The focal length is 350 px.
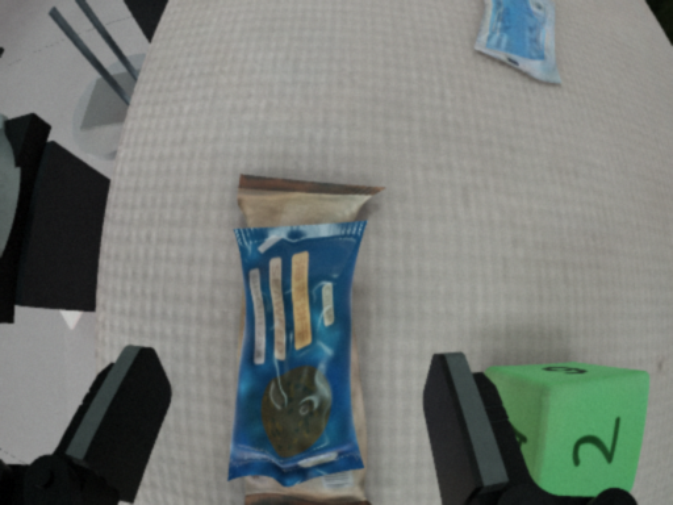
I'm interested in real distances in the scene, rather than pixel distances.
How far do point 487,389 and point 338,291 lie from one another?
75 mm

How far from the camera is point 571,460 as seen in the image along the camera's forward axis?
0.367ft

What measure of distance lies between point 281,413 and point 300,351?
2.6 cm

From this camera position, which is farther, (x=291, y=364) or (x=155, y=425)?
(x=291, y=364)

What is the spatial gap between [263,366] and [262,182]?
0.11 meters

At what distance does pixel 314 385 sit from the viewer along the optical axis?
12.8 centimetres

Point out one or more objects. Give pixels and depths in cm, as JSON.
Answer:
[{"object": "blue snack packet", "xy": [306, 417], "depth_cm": 12.4}]

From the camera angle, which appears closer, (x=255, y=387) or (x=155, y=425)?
(x=155, y=425)

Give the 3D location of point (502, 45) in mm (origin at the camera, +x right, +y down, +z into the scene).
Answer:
(134, -166, 225)

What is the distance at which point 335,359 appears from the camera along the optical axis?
132 mm

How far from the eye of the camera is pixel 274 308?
0.442 feet

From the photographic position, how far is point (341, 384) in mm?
131

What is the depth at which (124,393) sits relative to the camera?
0.213 ft

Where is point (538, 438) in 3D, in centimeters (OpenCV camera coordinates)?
(8.7, 8.0, 11.8)

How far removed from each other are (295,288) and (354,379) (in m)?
0.07

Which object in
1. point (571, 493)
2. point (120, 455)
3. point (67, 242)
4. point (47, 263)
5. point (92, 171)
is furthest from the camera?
point (92, 171)

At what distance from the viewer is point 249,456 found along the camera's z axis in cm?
13.3

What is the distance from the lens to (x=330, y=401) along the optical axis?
0.415ft
